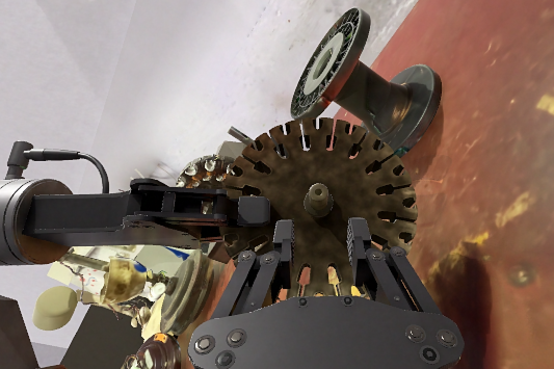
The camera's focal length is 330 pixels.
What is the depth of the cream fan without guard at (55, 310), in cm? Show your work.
True span ≈ 12.3 cm
Edges: (50, 330), (62, 285)
Span in the image = √((62 - 50)² + (330 - 285)²) = 47 px
Distance = focal length × true span / span in the image = 330 × 12.3 / 47 = 86.4 cm
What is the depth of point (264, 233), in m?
0.21
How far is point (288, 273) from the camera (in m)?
0.15
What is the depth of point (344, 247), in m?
0.21
